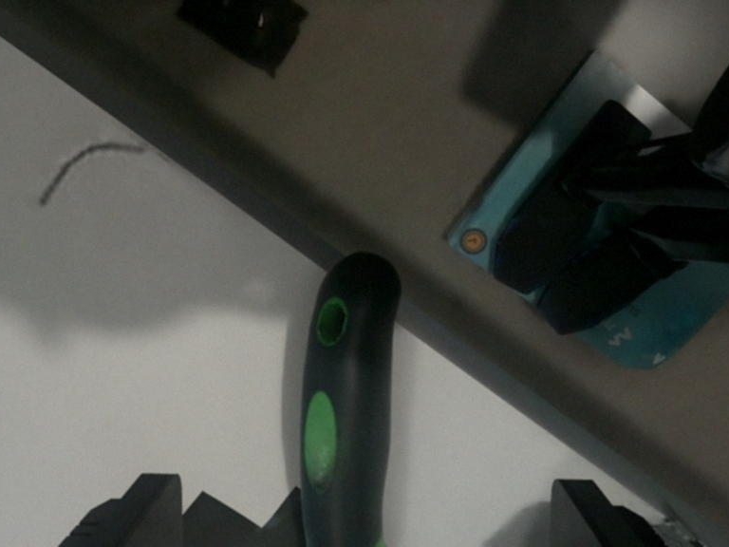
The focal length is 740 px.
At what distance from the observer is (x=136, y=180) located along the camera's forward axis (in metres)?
0.251

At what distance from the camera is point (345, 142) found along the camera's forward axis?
1000 millimetres

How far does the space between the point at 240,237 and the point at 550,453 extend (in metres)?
0.133

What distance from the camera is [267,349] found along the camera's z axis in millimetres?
266

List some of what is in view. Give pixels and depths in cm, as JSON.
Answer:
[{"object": "garden trowel", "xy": [364, 341], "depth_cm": 22.7}]

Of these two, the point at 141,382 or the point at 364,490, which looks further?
the point at 141,382

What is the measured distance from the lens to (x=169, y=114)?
1.015m

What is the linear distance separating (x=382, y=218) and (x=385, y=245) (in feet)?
0.126

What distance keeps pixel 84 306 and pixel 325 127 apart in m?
0.759

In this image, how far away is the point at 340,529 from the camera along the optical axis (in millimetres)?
244

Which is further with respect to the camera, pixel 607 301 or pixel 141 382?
pixel 607 301

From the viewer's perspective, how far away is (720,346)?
1030mm

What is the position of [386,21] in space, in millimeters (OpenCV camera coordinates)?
(28, -321, 946)

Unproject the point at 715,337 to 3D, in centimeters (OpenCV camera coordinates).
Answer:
(48.2, 8.8, 102.7)

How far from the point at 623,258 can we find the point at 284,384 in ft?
2.465

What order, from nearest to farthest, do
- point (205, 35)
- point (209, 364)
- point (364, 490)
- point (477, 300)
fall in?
point (364, 490), point (209, 364), point (205, 35), point (477, 300)

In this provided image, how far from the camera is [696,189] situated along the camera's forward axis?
63.0 cm

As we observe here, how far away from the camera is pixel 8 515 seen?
0.994ft
